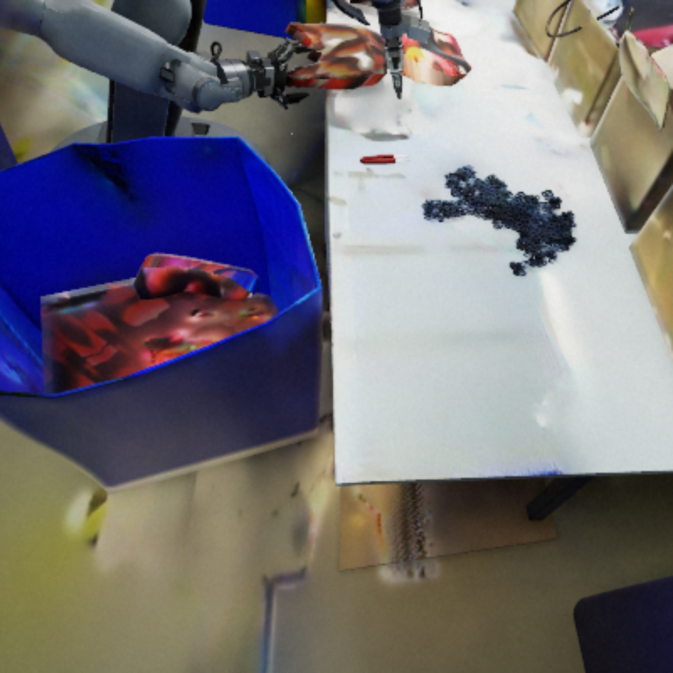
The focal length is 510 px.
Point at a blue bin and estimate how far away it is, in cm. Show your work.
Position in the image: (264, 387)
Edge pixels: (74, 143), (167, 479)
Span in pixels = sqrt((167 - 74)**2 + (479 - 143)**2) = 349 px
Actual span ~ 67.7 cm
Distance = focal length * actual span / span in pixels = 510 * 67.7 / 349 = 98.9 cm
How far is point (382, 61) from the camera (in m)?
1.18
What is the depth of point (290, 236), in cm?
94.7
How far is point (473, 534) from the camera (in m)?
1.15
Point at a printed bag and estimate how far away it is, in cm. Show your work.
Position in the image: (233, 281)
Edge pixels: (136, 276), (258, 276)
Span in pixels = 258 - 136 = 122 px
Actual span ~ 22.9 cm
Distance = focal length * actual span / span in pixels = 510 * 22.9 / 122 = 95.7 cm
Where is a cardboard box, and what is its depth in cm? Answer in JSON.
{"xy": [593, 64], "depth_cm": 111.9}
